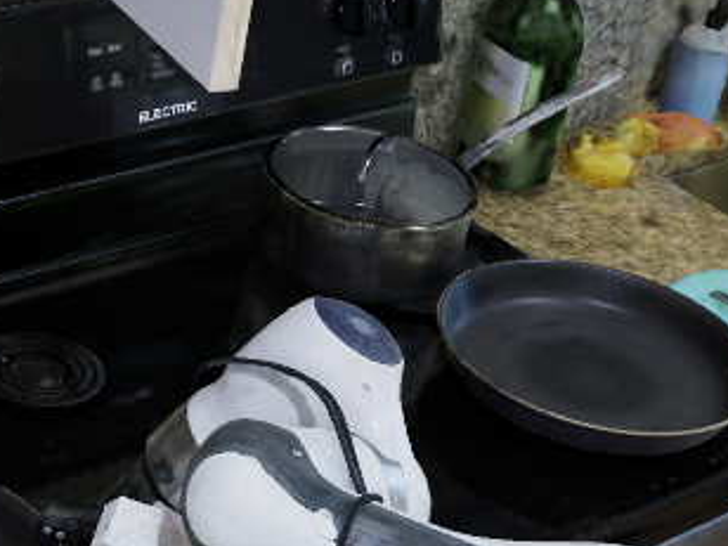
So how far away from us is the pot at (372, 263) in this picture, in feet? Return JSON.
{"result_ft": 6.7}
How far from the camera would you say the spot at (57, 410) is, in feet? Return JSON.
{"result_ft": 6.2}
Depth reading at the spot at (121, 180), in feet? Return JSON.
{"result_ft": 6.7}
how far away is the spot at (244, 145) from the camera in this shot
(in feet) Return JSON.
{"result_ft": 7.1}
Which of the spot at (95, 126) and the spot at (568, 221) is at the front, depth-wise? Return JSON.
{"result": "spot at (95, 126)"}
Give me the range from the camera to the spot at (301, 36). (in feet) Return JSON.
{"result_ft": 7.0}
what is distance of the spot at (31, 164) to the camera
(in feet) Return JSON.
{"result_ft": 6.5}
